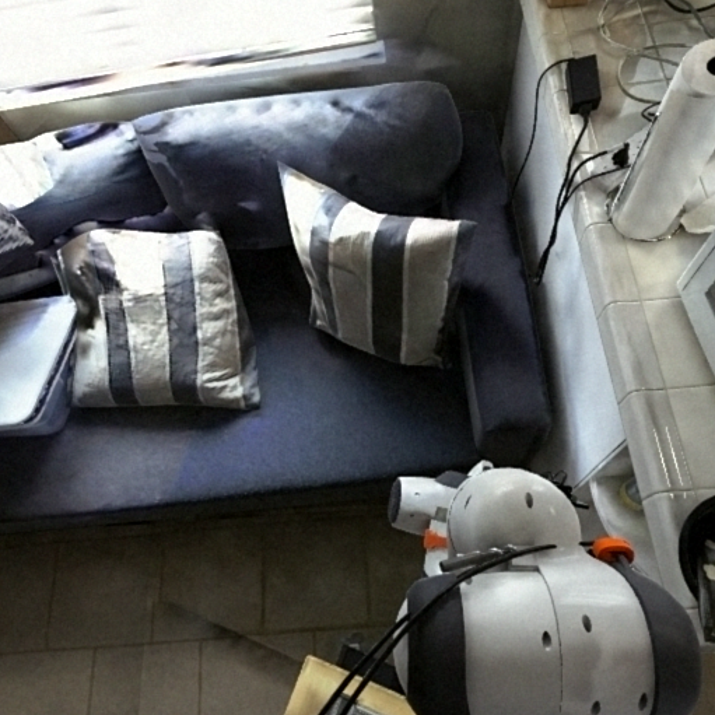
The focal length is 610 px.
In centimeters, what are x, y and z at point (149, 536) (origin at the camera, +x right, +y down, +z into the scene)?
(-62.7, 54.0, 181.7)

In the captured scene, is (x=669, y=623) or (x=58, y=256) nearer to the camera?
(x=669, y=623)

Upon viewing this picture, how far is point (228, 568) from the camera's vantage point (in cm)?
175.5

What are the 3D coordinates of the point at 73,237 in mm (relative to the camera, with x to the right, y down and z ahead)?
(-698, -294, 1518)

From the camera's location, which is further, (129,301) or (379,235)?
(129,301)

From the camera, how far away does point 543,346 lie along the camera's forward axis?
4.898ft

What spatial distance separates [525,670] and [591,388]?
826mm

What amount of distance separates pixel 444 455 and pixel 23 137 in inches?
56.86

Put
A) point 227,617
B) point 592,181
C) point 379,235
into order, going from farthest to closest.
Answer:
point 227,617 > point 379,235 > point 592,181

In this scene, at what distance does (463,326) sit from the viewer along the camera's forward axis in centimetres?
139.6

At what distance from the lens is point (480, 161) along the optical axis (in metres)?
1.52

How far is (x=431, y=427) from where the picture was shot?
4.693 ft

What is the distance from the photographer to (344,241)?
1.25 metres

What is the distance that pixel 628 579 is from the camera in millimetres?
441

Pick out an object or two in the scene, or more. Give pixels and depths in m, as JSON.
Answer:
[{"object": "black power adapter", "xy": [586, 80], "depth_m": 1.135}, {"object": "paper towel roll", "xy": [691, 136], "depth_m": 0.821}, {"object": "striped pillow", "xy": [400, 265], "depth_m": 1.235}]

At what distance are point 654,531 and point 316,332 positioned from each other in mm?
937

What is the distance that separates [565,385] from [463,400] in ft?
0.81

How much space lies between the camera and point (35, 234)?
1.49 m
